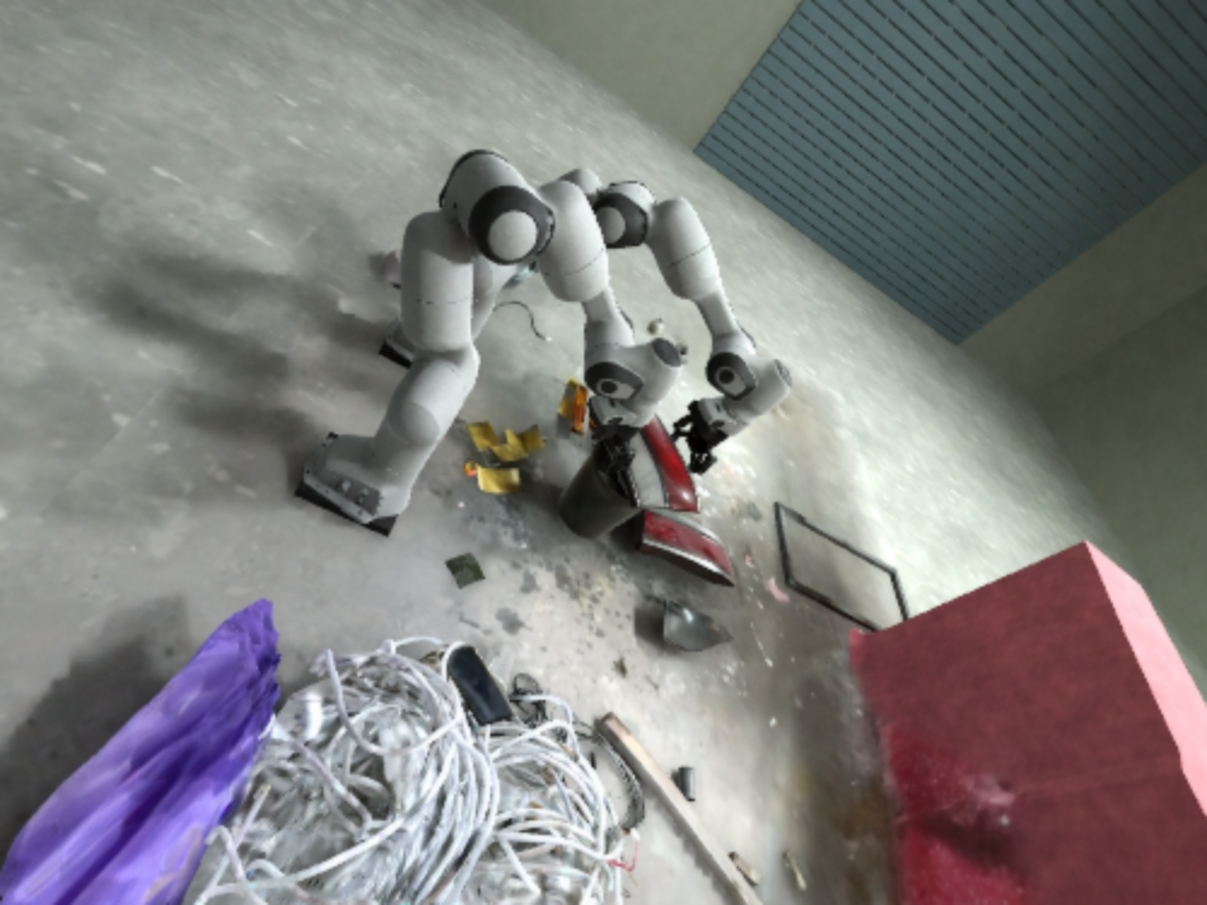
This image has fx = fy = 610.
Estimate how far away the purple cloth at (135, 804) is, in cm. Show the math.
Actual size ≈ 18.9 cm
Edges: (89, 757), (197, 866)
Size in the image = √((197 − 89)² + (866 − 757)²) = 153 px
Depth = focal length × actual size / size in the image = 610 × 18.9 / 153 = 75.4 cm
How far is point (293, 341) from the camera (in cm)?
144.7
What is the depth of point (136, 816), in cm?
73.7
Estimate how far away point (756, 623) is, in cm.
171.1
